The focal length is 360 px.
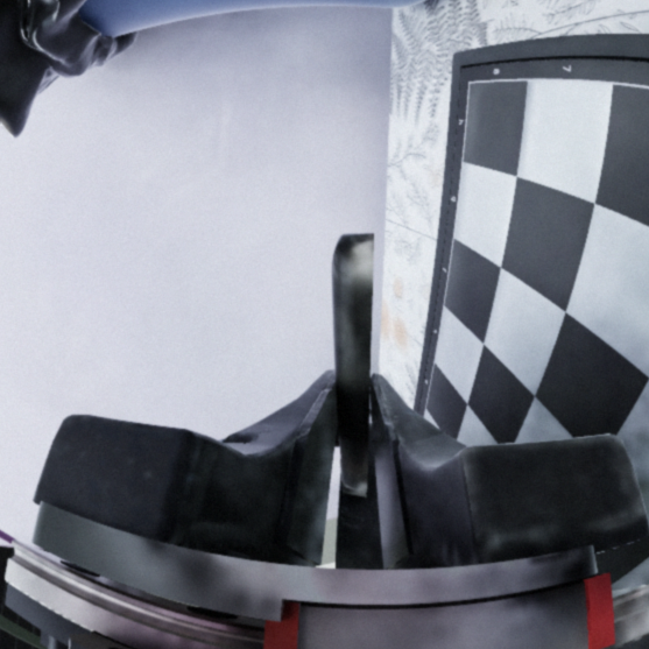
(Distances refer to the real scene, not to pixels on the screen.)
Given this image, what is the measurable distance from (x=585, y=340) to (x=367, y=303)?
0.067 metres

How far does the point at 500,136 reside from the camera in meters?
0.108

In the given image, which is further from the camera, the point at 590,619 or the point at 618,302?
the point at 618,302

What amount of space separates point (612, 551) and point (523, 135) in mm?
143

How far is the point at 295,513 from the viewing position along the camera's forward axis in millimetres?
66

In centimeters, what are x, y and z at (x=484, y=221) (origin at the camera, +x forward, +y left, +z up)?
(12.9, -6.3, 4.2)

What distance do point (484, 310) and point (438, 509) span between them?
0.117 m

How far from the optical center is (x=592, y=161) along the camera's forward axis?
73 millimetres

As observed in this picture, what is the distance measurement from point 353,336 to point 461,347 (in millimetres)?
77

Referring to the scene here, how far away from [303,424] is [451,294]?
0.362ft

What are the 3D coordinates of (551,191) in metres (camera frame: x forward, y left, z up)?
(0.091, -0.070, 0.043)

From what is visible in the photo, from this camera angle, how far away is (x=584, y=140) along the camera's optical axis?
0.073m

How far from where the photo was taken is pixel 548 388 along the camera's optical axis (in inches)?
4.15

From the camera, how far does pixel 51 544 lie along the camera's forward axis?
0.080 ft

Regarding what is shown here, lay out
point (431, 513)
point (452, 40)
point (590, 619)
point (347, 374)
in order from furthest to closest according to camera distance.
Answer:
point (452, 40) > point (347, 374) > point (431, 513) > point (590, 619)

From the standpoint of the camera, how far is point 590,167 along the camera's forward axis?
7.4 centimetres

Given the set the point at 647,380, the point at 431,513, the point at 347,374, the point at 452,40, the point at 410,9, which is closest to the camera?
the point at 431,513

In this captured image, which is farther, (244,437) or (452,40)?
(452,40)

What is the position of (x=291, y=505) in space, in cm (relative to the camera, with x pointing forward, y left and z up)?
(6.5, 0.7, -3.5)

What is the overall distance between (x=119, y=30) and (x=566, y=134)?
213mm

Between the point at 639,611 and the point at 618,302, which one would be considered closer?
the point at 639,611

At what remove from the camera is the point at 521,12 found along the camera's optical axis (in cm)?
9.5

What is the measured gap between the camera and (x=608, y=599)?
1.8cm
